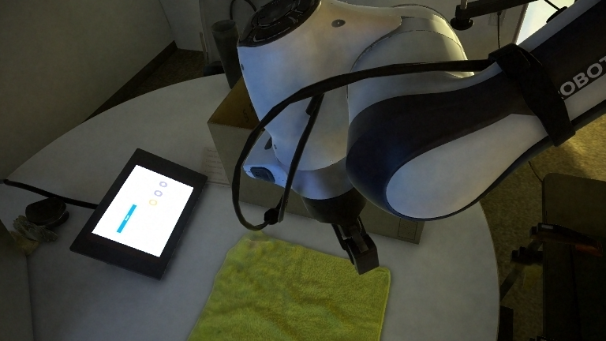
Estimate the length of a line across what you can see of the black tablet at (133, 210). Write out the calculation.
Actual size ≈ 19.7 cm
Edges: (104, 197), (182, 233)
Apparent size = √((182 − 104)² + (233 − 197)²) = 86 px
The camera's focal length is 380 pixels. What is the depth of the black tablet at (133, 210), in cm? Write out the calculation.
Distance = focal length × actual size ÷ apparent size = 380 × 19.7 ÷ 86 = 87.0 cm
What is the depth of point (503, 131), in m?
0.206
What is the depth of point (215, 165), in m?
1.063
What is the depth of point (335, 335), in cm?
71.1
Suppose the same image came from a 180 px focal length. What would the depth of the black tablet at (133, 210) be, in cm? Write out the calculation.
Distance = focal length × actual size ÷ apparent size = 180 × 19.7 ÷ 86 = 41.2 cm
